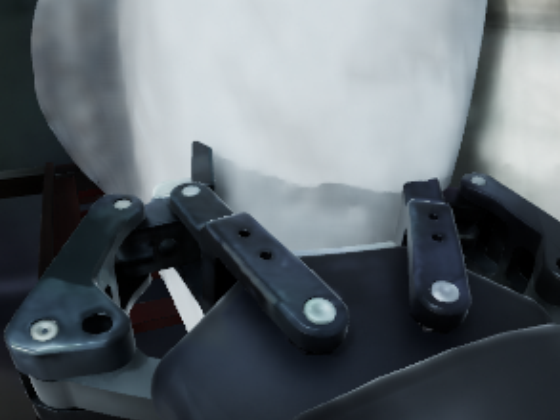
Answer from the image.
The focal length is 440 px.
The image puts the spot at pixel (x=283, y=350) at a depth of 7.7 cm.
The spot at pixel (x=297, y=149) sits 13.0 cm from the camera.
Seen from the camera, the spot at pixel (x=117, y=323) lies at a depth of 7.5 cm.
Along the camera's viewing axis, the spot at pixel (x=195, y=354) is 7.4 cm out.
In camera coordinates, the spot at pixel (x=442, y=37) has a depth of 11.4 cm.
